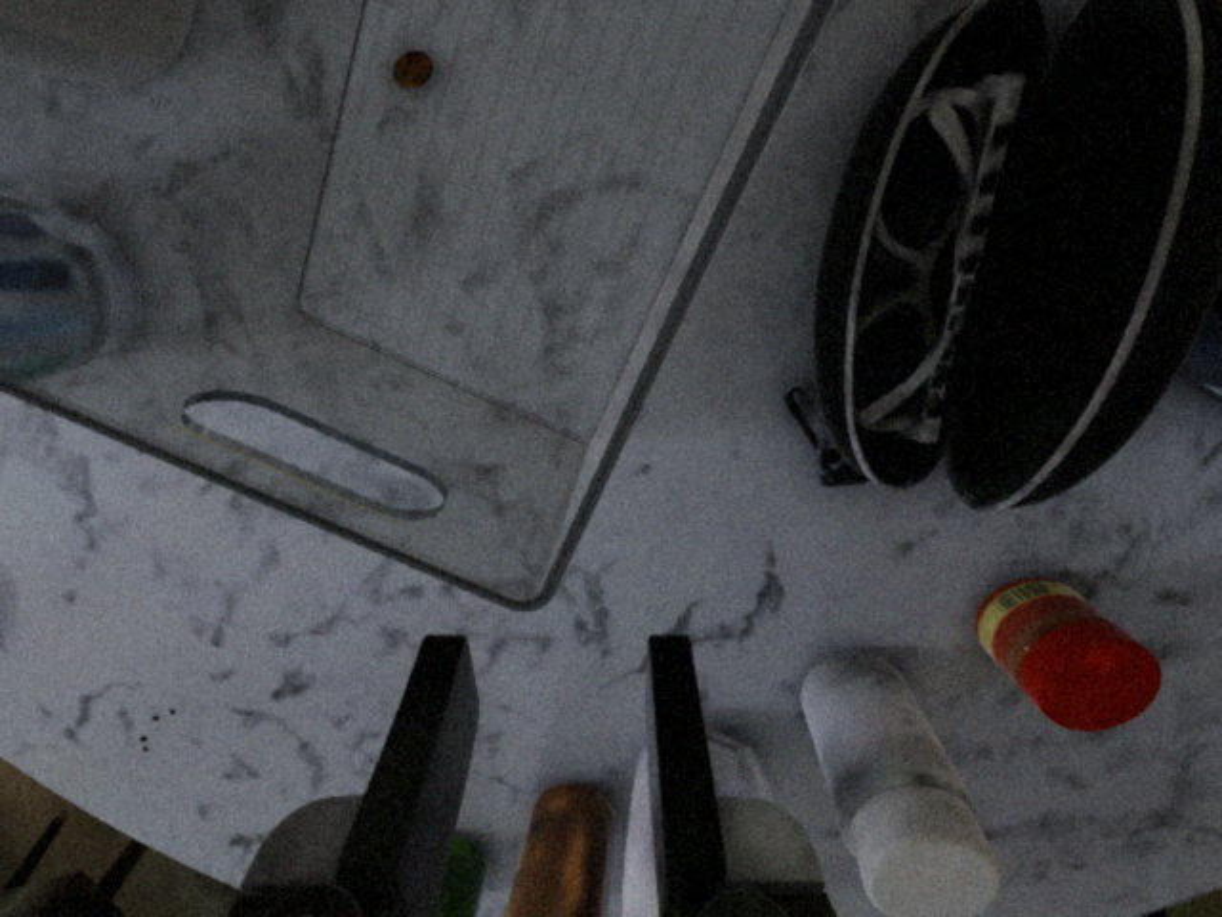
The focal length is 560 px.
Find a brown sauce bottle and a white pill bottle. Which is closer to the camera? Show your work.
Brown sauce bottle: pixel (583, 818), depth ≈ 30.8 cm
White pill bottle: pixel (865, 757), depth ≈ 22.7 cm
Compare the depths: 22.7 < 30.8
Closer to the camera: white pill bottle
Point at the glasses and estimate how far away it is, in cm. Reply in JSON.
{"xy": [940, 170], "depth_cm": 19.5}
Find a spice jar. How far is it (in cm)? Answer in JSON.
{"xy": [1032, 598], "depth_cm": 24.7}
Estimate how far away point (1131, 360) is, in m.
0.149
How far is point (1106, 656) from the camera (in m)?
0.218
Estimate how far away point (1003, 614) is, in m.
0.252
